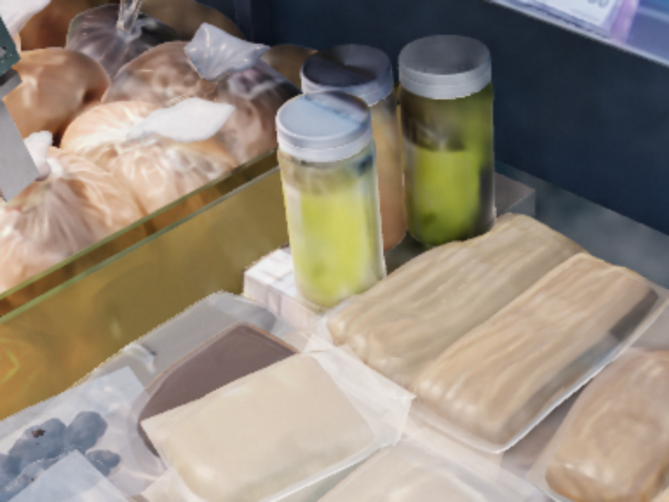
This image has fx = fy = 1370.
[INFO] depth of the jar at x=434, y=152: 90.9 cm
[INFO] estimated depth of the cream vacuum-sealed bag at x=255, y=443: 75.6 cm
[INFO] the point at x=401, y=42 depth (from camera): 111.4 cm
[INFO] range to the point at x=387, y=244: 94.9 cm
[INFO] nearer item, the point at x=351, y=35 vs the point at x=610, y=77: the point at x=610, y=77
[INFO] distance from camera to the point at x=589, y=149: 101.2 cm
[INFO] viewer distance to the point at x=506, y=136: 107.3 cm
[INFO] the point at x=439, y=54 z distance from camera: 90.1 cm
